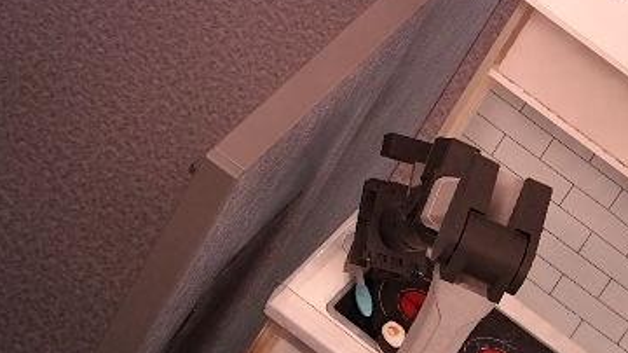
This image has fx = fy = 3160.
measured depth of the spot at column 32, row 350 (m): 4.3
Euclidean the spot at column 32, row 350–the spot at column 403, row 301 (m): 0.8
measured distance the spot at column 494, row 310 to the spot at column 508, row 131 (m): 0.2
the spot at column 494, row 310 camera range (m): 3.7
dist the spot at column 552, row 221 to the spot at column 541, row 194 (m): 0.5
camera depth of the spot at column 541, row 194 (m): 3.2
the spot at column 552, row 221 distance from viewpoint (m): 3.7
